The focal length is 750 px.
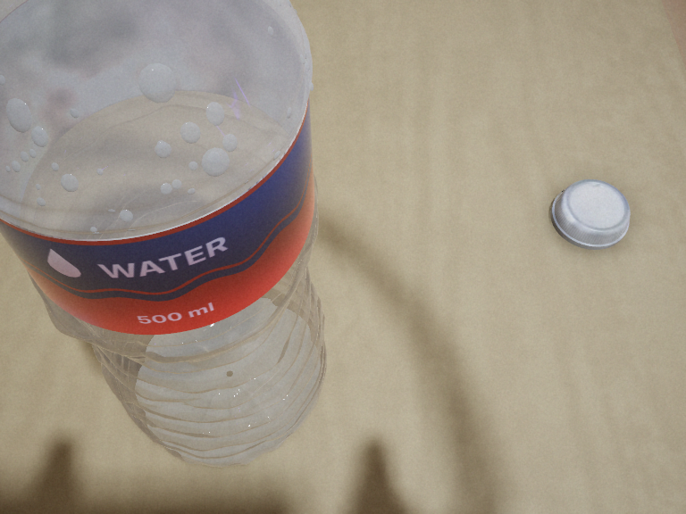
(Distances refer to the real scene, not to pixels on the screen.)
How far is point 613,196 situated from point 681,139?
2.15 inches

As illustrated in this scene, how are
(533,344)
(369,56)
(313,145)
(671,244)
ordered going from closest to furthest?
(533,344) → (671,244) → (313,145) → (369,56)

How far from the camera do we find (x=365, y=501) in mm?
240

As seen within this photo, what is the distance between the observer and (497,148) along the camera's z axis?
314mm

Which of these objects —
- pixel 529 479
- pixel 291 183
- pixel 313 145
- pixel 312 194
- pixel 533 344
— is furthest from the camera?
pixel 313 145

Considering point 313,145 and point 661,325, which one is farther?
point 313,145

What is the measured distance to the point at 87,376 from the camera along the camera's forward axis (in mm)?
262

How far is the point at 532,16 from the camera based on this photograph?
0.355m

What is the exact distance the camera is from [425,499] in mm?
241

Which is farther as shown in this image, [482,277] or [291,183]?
[482,277]

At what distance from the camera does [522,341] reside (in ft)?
0.882

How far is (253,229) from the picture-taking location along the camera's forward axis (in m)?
0.132

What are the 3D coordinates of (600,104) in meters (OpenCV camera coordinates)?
(0.112, -0.066, 0.326)

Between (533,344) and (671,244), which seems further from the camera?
(671,244)

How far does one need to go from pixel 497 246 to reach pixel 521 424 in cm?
7.1

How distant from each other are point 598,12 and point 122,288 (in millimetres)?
302

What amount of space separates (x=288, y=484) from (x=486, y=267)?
10.9 cm

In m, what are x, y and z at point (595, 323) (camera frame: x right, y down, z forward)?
(0.092, 0.024, 0.273)

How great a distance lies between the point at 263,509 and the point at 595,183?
0.174 metres

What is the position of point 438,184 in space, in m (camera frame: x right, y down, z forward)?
(0.039, -0.030, 0.305)

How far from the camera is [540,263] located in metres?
0.285

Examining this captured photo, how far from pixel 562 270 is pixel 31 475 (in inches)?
7.88

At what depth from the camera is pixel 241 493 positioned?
0.792 ft
